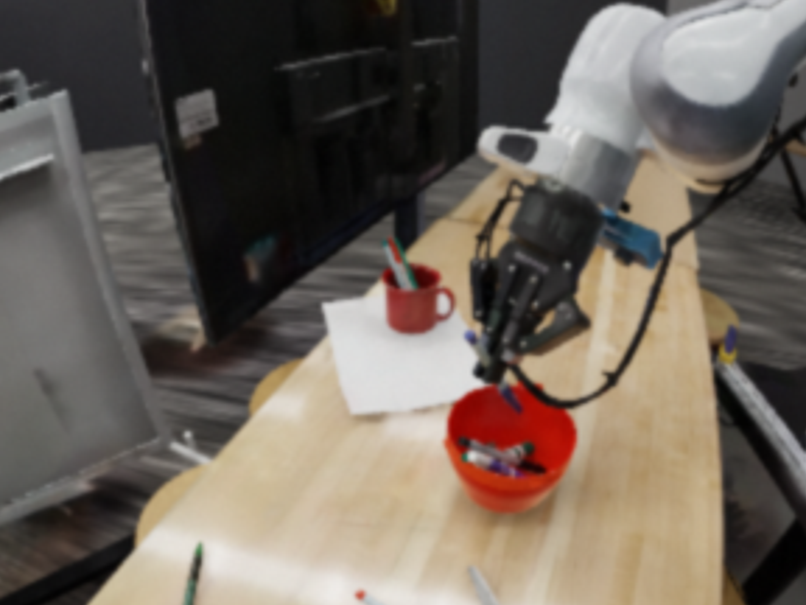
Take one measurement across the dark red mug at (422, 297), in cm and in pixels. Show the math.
Actual span: about 9.9 cm
Edges: (386, 302), (453, 294)
Span in pixels = sqrt((453 - 386)^2 + (302 - 294)^2) = 67 px
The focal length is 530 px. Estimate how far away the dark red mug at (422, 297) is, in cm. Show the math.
Depth = focal length * actual span / span in pixels = 530 * 9.9 / 67 = 78.3 cm
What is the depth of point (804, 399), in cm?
69.5
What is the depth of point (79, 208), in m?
1.136
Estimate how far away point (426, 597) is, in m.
0.457
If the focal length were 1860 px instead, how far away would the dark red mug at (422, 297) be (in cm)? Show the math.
Depth = focal length * actual span / span in pixels = 1860 * 9.9 / 67 = 274.8 cm
